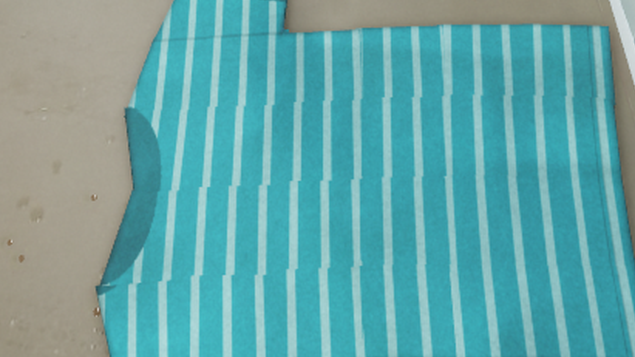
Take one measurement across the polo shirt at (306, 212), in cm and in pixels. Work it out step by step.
Real span ≈ 42.4 cm
Edges: (114, 239), (620, 170)
Span in pixels = sqrt((620 - 114)^2 + (239 - 170)^2) = 511 px
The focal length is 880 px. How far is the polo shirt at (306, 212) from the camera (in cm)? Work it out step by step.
Depth = focal length * real span / span in pixels = 880 * 42.4 / 511 = 73.0 cm
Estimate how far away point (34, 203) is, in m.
0.780
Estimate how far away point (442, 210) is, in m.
0.725
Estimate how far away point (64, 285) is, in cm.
73.8
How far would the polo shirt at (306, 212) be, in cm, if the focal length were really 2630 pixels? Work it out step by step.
Depth = focal length * real span / span in pixels = 2630 * 42.4 / 511 = 218.2 cm
